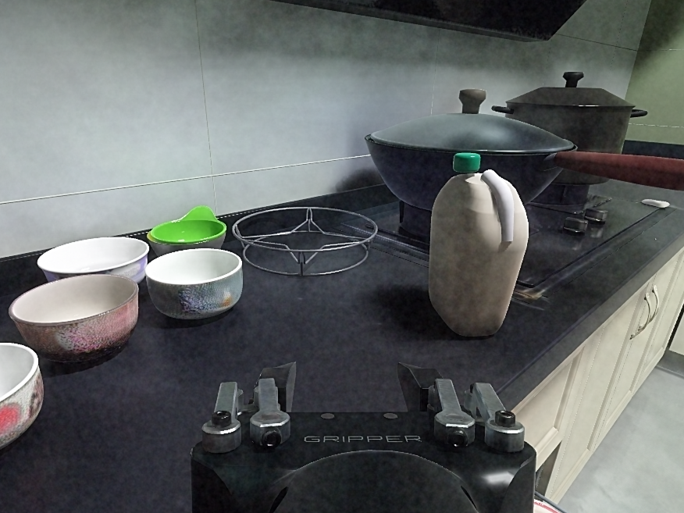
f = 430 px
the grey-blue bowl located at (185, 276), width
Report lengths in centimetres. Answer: 10.7
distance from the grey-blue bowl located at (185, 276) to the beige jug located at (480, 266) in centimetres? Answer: 37.3
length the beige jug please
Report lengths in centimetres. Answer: 17.8
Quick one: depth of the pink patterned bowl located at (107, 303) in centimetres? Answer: 49.3
